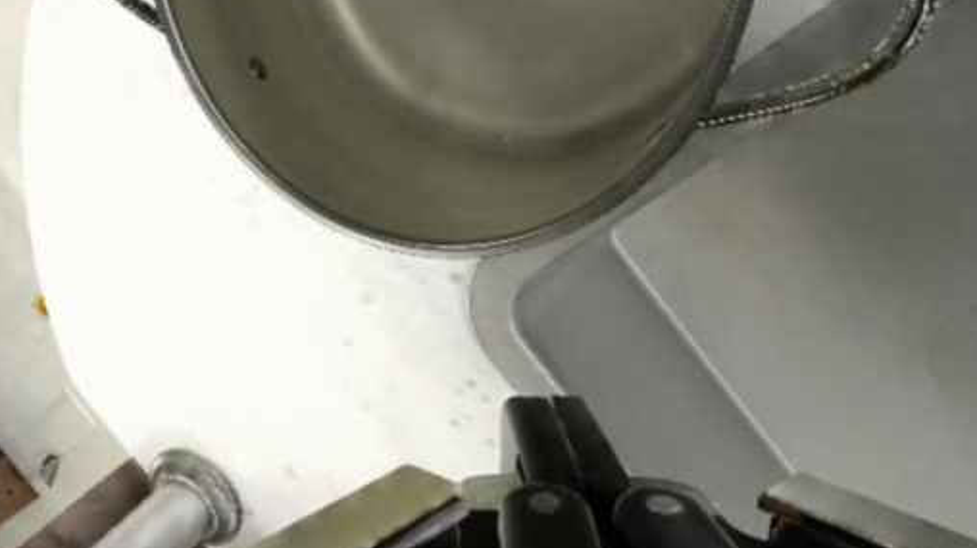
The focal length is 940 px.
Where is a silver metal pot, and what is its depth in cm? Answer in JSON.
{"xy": [574, 43], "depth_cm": 23.2}
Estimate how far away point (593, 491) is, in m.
0.133
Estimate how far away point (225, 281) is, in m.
0.325
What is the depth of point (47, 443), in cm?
144.5
